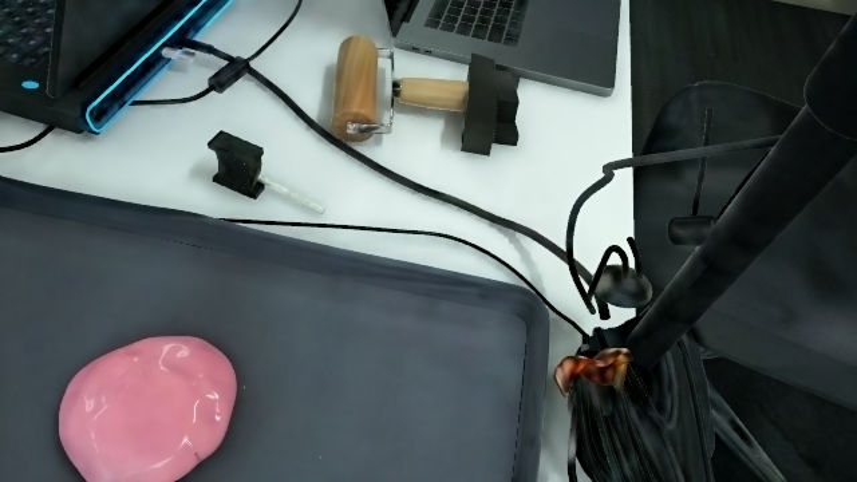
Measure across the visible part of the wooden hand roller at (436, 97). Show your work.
True size ≈ 17.8 cm
Edges: (333, 86), (517, 106)
Size in pixels = √((517 - 333)² + (106 - 86)²) = 185 px
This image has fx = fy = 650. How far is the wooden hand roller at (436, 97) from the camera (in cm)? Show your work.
Depth = focal length · true size / size in pixels = 650 · 17.8 / 185 = 62.5 cm
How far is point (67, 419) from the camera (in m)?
0.391
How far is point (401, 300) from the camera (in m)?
0.501
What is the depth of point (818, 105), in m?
0.227
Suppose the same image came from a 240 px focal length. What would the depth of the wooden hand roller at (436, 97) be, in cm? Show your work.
Depth = focal length · true size / size in pixels = 240 · 17.8 / 185 = 23.1 cm
